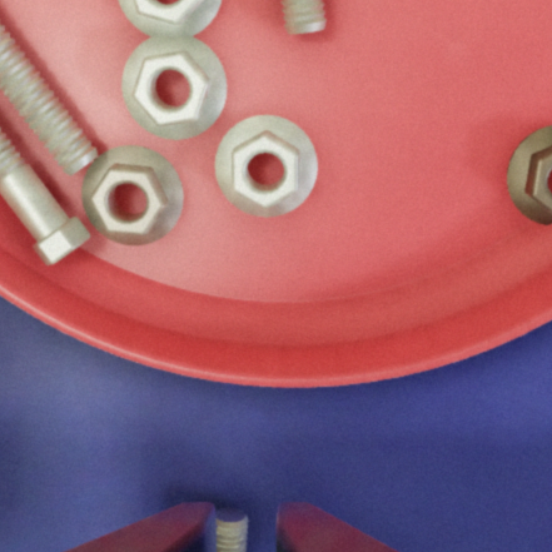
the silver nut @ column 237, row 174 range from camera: 12.7cm.
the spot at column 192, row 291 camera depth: 13.7cm.
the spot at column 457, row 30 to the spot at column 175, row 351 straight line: 5.7cm.
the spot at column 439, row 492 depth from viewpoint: 14.8cm.
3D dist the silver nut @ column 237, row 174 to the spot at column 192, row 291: 2.0cm.
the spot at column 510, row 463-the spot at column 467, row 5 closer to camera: The spot at column 467, row 5.
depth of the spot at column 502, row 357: 14.2cm.
